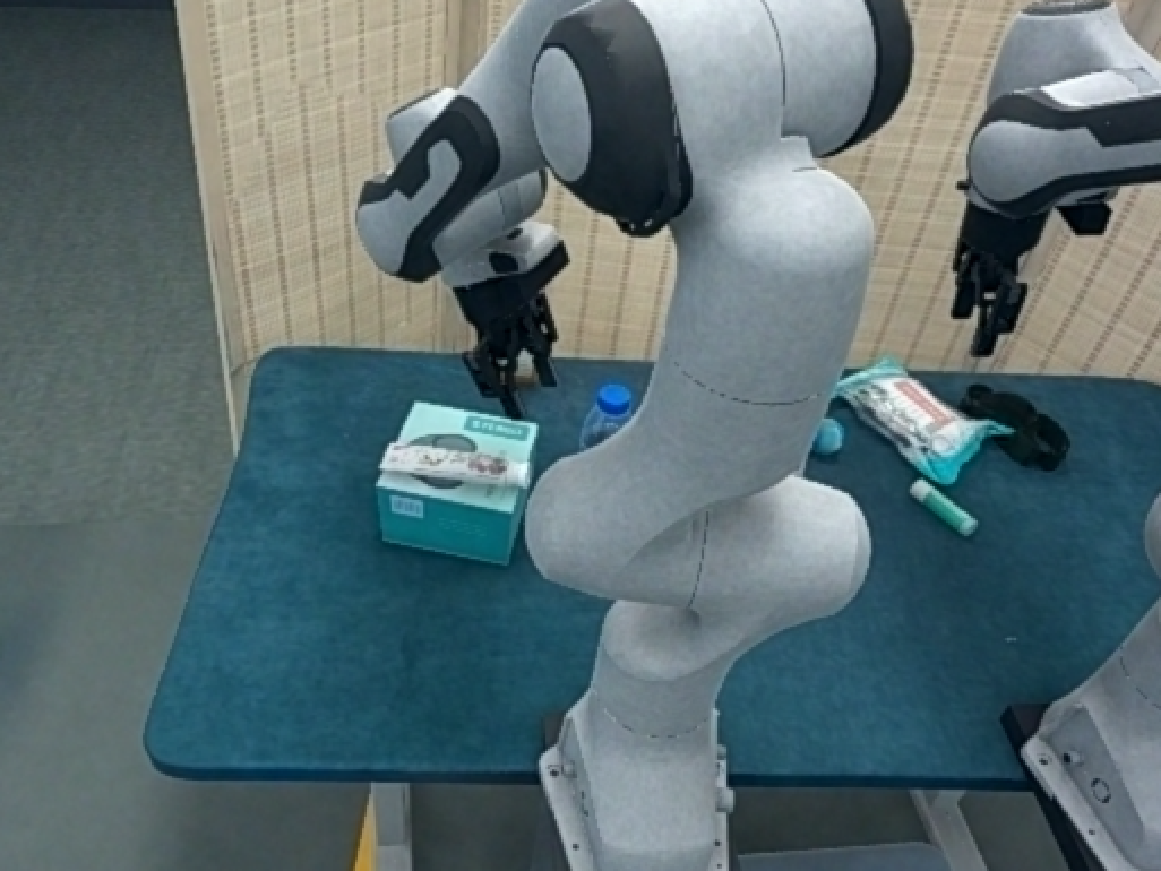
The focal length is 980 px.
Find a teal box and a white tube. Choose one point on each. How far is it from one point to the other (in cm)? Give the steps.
Teal box: at (403, 510), depth ≈ 116.1 cm
White tube: at (510, 473), depth ≈ 113.0 cm
Difference across the image ≈ 13.2 cm
Depth difference = 116.1 − 113.0 = 3.1 cm
Total distance = √(difference across the image² + depth difference²) = √(13.2² + 3.1²) = 13.6 cm
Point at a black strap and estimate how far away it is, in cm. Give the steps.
Position in the image: (992, 403)
Edges: (966, 389), (1061, 460)
Span in pixels = √((1061 − 966)² + (460 − 389)²) = 119 px
Real span ≈ 16.8 cm
Depth = focal length × real span / span in pixels = 980 × 16.8 / 119 = 138.4 cm
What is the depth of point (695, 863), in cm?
86.2
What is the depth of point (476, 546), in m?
1.176
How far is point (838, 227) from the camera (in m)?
0.501
